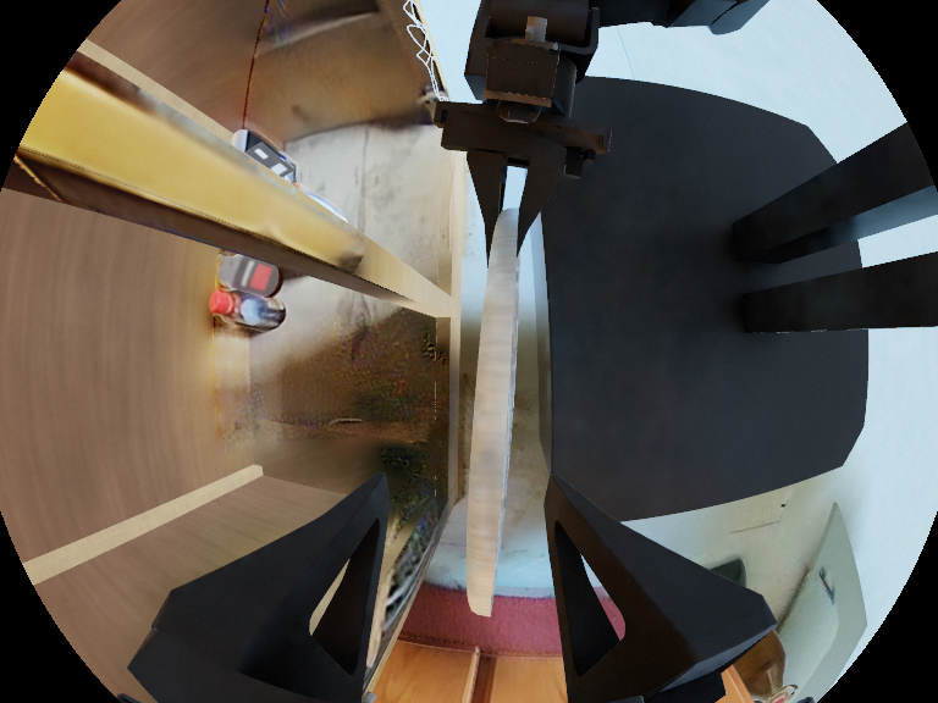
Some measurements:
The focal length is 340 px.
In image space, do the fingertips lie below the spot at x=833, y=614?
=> no
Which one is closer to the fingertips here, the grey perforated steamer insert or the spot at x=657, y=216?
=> grey perforated steamer insert
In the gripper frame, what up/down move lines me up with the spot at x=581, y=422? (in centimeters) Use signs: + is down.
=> +13.0
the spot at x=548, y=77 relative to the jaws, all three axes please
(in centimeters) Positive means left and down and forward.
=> (-2.9, -13.6, +4.1)
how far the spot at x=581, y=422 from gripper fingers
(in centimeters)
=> 29.4
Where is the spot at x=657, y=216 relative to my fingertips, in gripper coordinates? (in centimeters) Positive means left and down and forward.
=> (-22.9, -10.3, +30.3)
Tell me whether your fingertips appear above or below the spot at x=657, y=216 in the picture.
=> below
